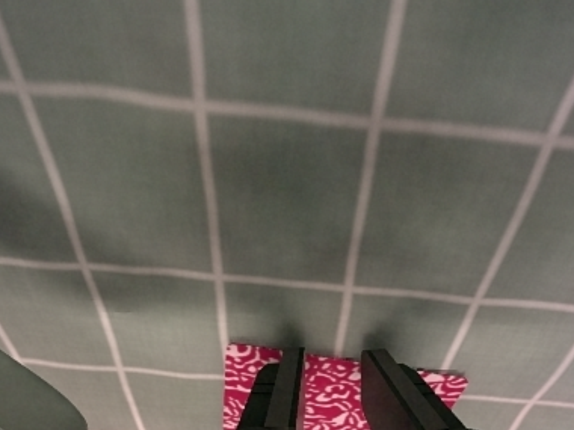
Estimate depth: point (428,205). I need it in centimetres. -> 7.1 centimetres
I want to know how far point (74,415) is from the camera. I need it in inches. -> 2.6 inches
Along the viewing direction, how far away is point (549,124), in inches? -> 2.3 inches
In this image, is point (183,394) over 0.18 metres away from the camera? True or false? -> false
